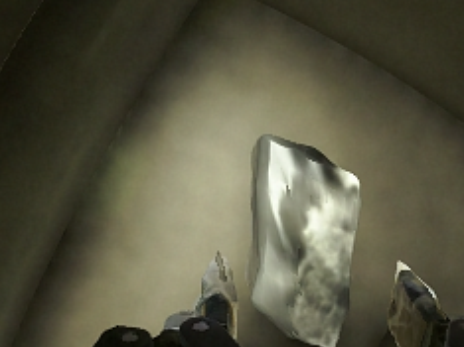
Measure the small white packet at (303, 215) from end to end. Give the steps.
True size ≈ 7.9 cm
Edge pixels: (297, 338), (307, 146)
Size in pixels = √((307 - 297)² + (338 - 146)²) = 192 px
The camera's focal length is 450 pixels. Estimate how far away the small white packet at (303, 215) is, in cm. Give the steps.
Distance = focal length × true size / size in pixels = 450 × 7.9 / 192 = 18.5 cm
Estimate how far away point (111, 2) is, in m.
0.160
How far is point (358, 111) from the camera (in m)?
0.251
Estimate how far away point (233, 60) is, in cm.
25.2
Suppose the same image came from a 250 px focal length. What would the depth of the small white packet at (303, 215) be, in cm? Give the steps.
Distance = focal length × true size / size in pixels = 250 × 7.9 / 192 = 10.3 cm
